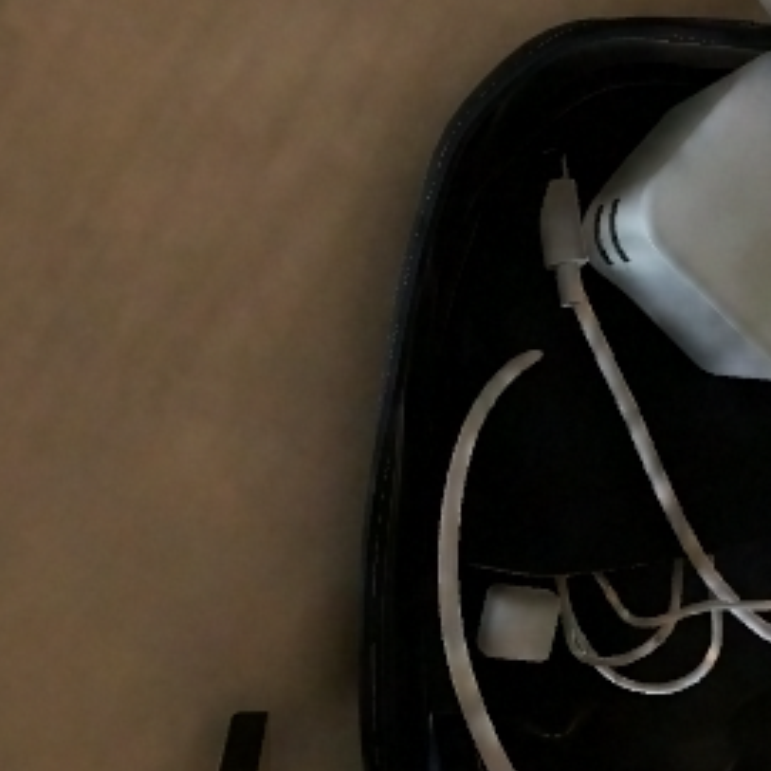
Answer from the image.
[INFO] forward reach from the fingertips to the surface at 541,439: 0.6 cm
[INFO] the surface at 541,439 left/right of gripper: Right
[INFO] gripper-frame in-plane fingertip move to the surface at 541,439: Right: 3.6 cm, up: 6.2 cm
